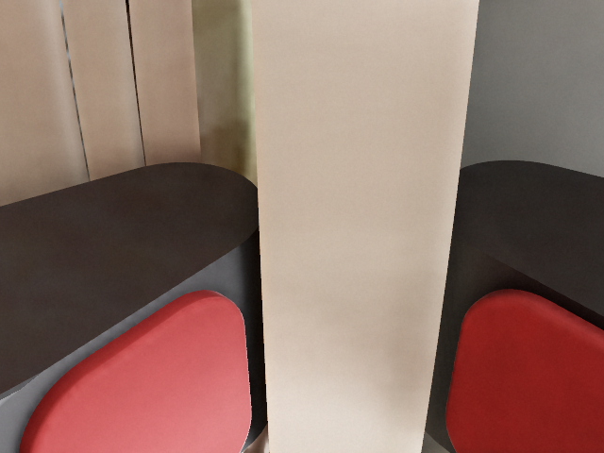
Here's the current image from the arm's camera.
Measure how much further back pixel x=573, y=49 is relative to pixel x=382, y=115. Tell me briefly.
Roughly 8.8cm farther from the camera.
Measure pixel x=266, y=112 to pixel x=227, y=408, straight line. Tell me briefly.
Estimated: 4.0cm.
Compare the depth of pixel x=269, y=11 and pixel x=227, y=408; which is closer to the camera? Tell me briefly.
The nearer one is pixel x=269, y=11.
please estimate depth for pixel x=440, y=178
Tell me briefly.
Roughly 7.2cm from the viewpoint.
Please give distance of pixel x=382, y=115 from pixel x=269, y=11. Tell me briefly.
About 1.6cm.
